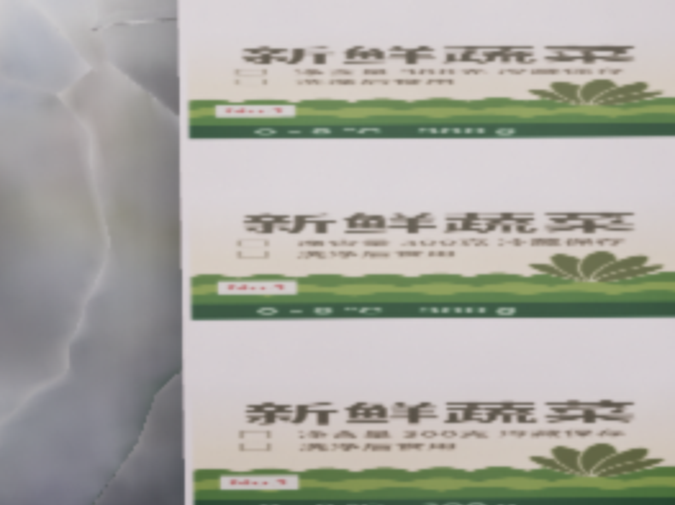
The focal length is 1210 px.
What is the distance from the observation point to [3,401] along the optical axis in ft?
0.466

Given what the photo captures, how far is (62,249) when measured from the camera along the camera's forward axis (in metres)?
0.141

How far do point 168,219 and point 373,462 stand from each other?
38 mm

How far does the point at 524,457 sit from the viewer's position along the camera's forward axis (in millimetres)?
121

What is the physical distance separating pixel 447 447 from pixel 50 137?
6.0cm

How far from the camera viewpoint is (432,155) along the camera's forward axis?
0.121 m

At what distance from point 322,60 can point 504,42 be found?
0.018 meters

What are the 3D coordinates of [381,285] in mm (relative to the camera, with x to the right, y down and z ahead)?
(4, 3, 122)

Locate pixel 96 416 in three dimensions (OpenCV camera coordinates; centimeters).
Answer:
(-2.7, 1.9, 14.1)

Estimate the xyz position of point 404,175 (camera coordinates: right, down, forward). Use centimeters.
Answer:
(0.7, -0.8, 12.2)

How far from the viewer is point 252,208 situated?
0.404 feet

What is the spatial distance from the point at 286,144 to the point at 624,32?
3.6 cm

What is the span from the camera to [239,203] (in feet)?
0.404

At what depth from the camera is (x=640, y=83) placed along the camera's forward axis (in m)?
0.120

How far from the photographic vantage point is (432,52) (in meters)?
0.121

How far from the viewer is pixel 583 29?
0.393 ft
